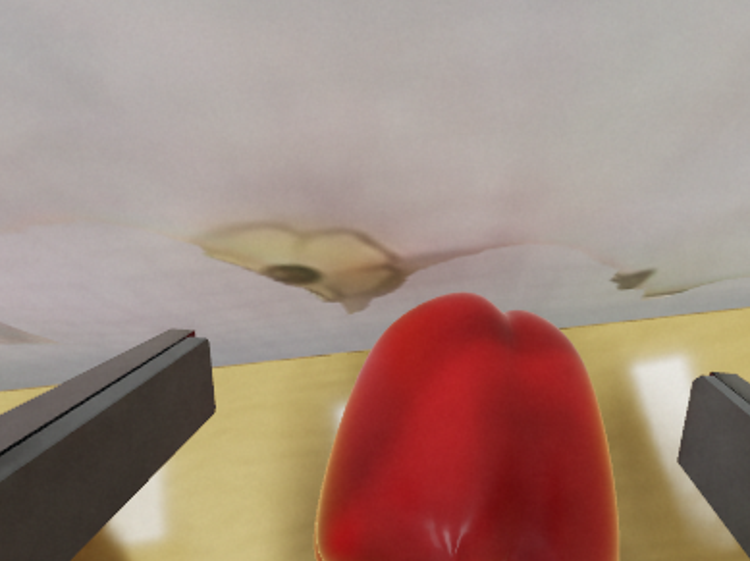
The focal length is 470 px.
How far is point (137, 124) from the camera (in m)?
0.07
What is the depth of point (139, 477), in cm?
6.3
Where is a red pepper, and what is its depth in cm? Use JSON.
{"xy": [486, 482], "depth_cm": 8.6}
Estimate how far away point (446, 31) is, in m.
0.06
